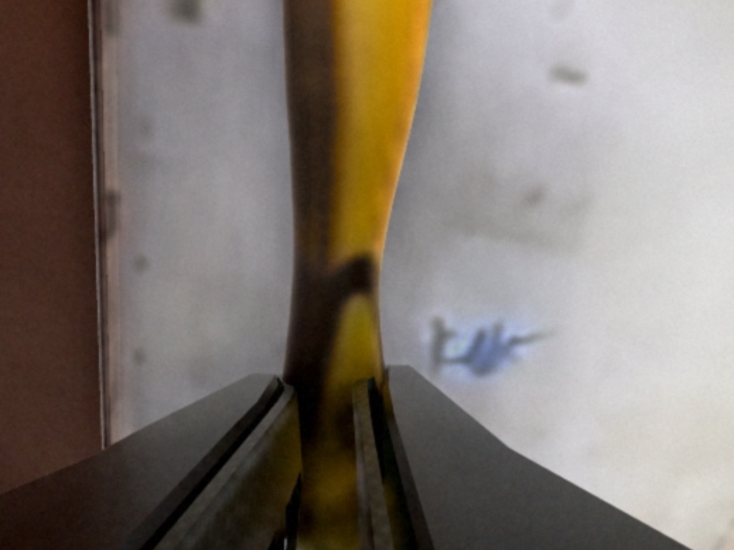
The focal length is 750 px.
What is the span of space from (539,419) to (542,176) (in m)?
0.04

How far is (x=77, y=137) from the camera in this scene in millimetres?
95

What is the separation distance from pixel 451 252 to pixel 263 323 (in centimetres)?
2.8

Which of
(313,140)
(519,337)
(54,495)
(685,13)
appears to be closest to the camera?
(54,495)

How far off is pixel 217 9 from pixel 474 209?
0.125 ft

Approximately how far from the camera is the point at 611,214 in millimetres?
95

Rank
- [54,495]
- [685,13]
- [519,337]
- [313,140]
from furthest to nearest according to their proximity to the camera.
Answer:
[519,337] > [685,13] > [313,140] > [54,495]

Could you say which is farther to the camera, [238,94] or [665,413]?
[665,413]

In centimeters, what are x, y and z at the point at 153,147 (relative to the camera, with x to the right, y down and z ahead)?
(-2.6, -1.5, 9.3)

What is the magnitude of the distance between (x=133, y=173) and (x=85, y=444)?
49mm

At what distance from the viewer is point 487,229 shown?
0.10m

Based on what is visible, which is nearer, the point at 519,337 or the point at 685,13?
the point at 685,13

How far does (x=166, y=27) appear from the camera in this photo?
0.09 m

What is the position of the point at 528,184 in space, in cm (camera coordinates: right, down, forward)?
(2.0, -1.1, 9.3)

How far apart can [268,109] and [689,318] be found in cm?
6.2

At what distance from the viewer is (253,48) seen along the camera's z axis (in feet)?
0.28

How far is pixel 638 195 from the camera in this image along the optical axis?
94 mm

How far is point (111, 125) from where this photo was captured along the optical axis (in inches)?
3.54

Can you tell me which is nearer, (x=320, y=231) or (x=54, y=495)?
(x=54, y=495)

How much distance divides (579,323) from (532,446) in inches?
0.89

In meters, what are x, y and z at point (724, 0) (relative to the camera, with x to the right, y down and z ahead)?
(0.039, -0.030, 0.083)

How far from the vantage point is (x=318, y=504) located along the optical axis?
0.08m

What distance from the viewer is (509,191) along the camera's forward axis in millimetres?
94
